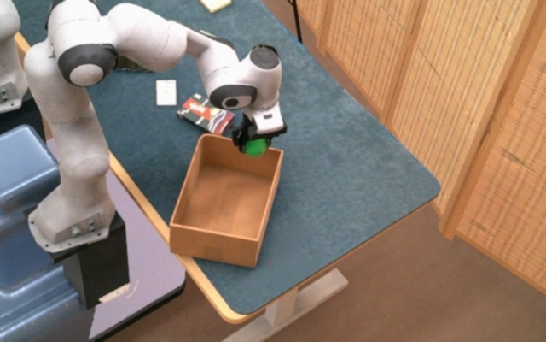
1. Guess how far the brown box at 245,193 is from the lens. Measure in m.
2.59 meters
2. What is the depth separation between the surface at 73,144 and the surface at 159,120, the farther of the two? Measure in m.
0.57 meters
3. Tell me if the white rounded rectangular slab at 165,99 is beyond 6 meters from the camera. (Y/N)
N
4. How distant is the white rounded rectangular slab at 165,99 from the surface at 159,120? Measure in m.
0.07 meters
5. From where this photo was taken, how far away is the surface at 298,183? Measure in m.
2.63 meters
